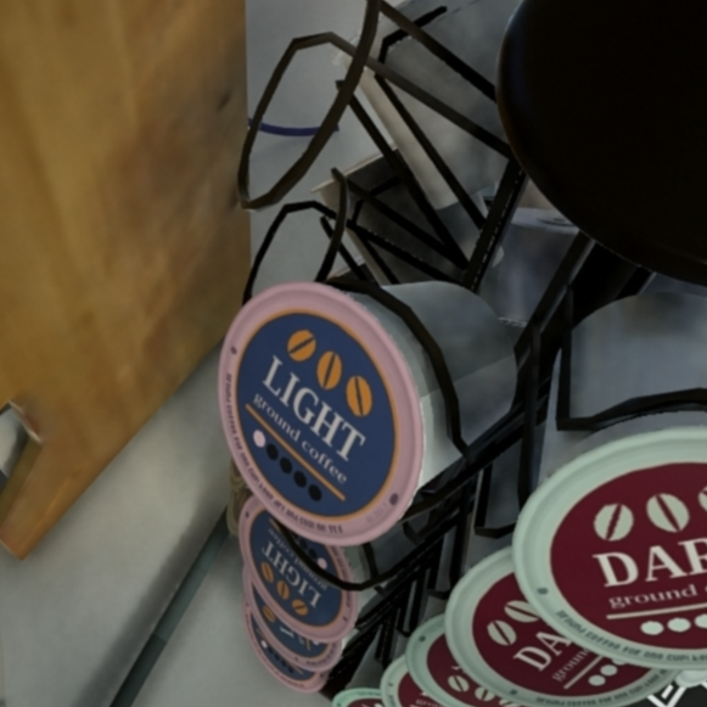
- Depth-wise, pixel (x=559, y=74) or pixel (x=531, y=650): which comes first?
- Going with pixel (x=559, y=74).
- Would you say pixel (x=57, y=251) or pixel (x=679, y=419) is farther from the camera?
- Probably pixel (x=57, y=251).
- At what distance from the camera does pixel (x=158, y=151) appear?
- It's roughly 325 mm from the lens.
- Is the separation between pixel (x=26, y=318) and the camera under 500 mm?
- Yes.
- Pixel (x=595, y=425): less than 68 mm from camera?
- No.
- What's the distance between pixel (x=679, y=419) and pixel (x=26, y=318)?
- Just about 245 mm.
